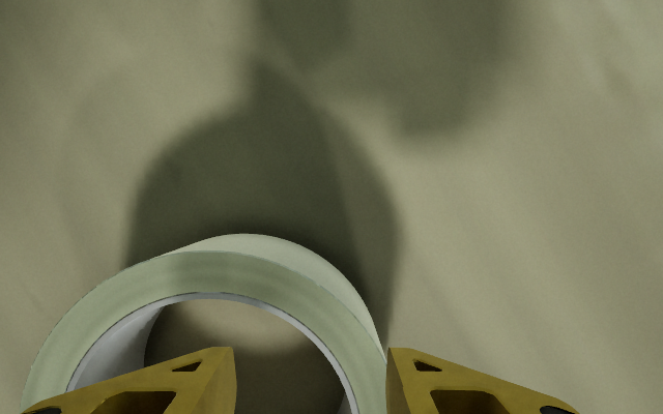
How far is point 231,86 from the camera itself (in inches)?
6.24

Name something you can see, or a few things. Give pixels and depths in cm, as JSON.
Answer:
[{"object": "off-white tape roll", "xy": [332, 321], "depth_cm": 11.2}]

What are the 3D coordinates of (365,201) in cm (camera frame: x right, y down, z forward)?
(1.3, -0.2, 16.0)

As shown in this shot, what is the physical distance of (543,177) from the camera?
160 mm

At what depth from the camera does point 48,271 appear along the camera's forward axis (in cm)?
16.0

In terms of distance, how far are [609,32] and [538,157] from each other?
0.053 m

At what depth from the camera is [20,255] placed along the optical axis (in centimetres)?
16.0

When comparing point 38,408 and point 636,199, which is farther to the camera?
point 636,199

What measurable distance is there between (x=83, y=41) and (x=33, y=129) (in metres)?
0.037

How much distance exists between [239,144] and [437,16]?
87mm

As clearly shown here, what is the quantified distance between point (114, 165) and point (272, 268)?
8.7cm

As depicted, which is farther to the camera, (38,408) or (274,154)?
(274,154)

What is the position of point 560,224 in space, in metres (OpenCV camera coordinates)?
(0.086, 0.006, 0.160)

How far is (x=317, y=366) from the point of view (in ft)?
0.530

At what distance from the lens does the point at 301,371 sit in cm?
16.2

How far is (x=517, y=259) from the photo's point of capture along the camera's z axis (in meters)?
0.161

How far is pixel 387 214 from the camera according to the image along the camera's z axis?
0.160 m
